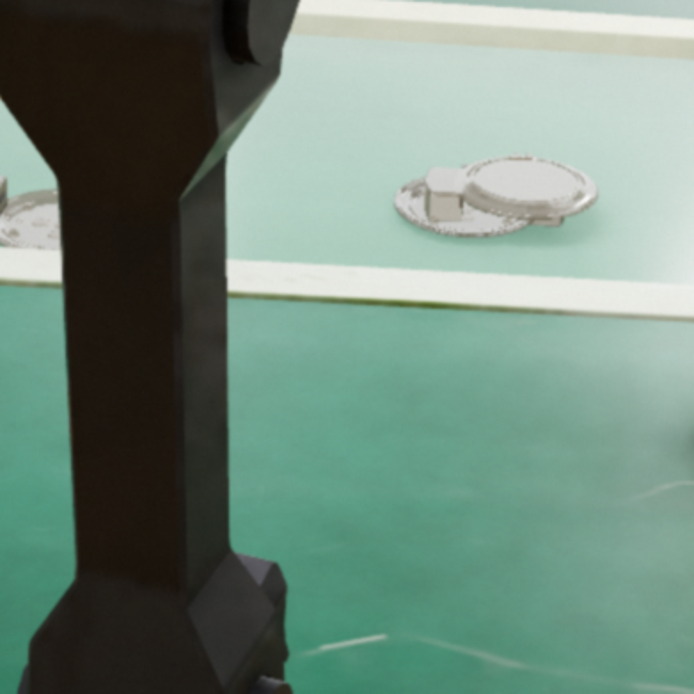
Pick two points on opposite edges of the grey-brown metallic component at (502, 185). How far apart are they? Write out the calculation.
Real size ≈ 10.8 cm
Opposite edges: (425, 187), (594, 184)
Size in the image = √((594 - 425)² + (187 - 184)²) = 169 px
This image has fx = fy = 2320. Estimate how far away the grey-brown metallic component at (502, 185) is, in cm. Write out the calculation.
Distance = focal length · real size / size in the image = 2320 · 10.8 / 169 = 148.3 cm
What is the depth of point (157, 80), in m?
0.635
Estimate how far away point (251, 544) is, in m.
1.087
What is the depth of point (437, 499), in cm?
113.6
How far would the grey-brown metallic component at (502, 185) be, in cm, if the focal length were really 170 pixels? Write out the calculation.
Distance = focal length · real size / size in the image = 170 · 10.8 / 169 = 10.9 cm
